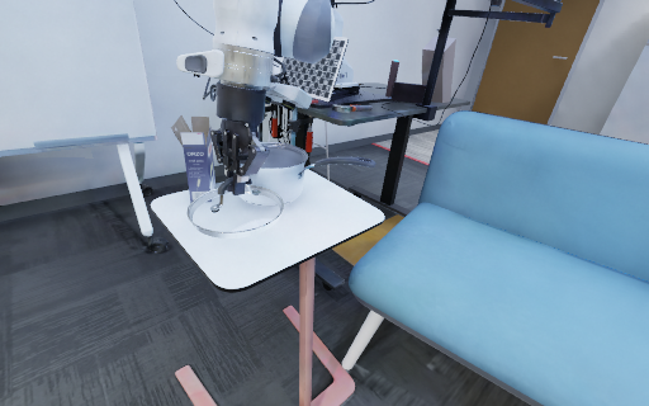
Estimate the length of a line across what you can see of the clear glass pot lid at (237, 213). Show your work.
True size ~ 10.1 cm
Edges: (220, 184), (251, 235)
Apparent size = sqrt((251 - 220)**2 + (235 - 184)**2) = 60 px
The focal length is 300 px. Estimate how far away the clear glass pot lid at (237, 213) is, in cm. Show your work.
Distance from the camera = focal length * true size / apparent size = 300 * 10.1 / 60 = 50.5 cm
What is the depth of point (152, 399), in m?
0.883
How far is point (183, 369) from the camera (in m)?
0.959
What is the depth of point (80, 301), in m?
1.161
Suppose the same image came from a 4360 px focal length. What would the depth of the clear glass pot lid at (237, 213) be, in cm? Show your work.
Distance from the camera = focal length * true size / apparent size = 4360 * 10.1 / 60 = 733.9 cm
